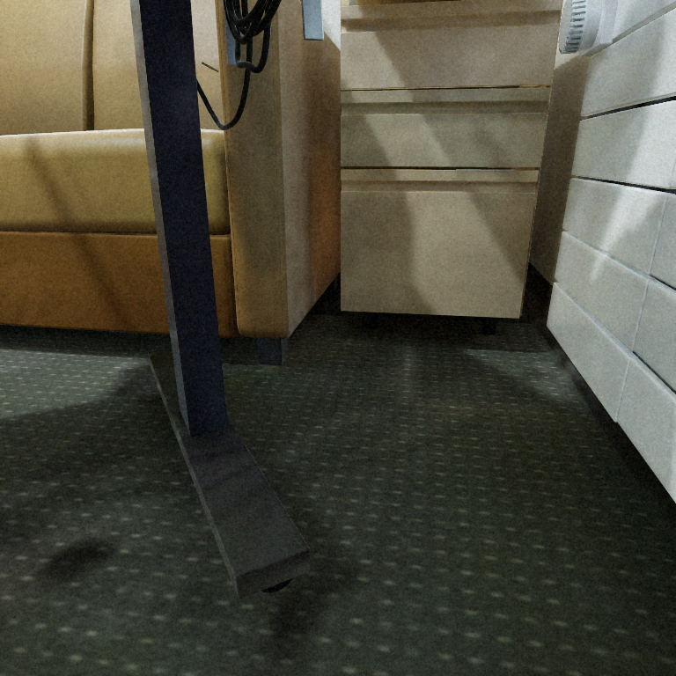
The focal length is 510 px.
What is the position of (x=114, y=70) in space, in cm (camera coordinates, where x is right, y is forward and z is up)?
(-62.0, 141.2, 74.3)

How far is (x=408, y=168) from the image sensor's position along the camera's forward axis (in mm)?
1023

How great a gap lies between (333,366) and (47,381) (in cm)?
56.2

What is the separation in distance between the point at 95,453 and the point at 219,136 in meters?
0.580

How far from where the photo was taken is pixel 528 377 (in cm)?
100.1

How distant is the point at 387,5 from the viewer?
910 millimetres

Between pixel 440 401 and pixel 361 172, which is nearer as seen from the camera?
pixel 440 401

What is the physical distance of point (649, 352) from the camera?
43.8 cm

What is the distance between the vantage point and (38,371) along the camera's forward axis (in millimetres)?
1043

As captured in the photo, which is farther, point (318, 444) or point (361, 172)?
point (361, 172)

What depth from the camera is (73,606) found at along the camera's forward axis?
0.503 metres

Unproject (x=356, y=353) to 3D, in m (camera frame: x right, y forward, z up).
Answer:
(0.040, 1.123, -0.034)

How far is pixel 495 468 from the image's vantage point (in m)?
0.715

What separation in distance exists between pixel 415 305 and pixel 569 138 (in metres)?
0.524

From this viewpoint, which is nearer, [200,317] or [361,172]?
[200,317]

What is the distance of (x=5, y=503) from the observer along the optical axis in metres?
0.650

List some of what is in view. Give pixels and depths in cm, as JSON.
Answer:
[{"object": "wooden drawer", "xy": [391, 241], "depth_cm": 105.6}]

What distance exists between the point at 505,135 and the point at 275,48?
17.47 inches
